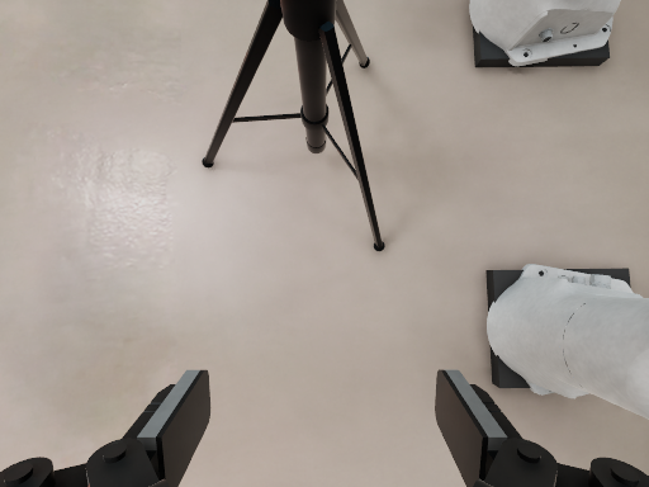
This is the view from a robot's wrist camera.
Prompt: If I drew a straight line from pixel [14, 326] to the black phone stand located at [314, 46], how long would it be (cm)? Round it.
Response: They're about 61cm apart.

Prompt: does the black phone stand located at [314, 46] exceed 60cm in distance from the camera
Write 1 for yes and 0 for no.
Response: 0

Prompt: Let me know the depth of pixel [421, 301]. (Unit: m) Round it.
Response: The camera is 0.54m from pixel [421, 301].

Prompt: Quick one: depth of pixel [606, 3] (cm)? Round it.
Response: 48cm or so.

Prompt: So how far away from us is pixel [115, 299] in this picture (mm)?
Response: About 535mm from the camera.

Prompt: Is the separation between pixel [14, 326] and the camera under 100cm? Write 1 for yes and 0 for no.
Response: 1

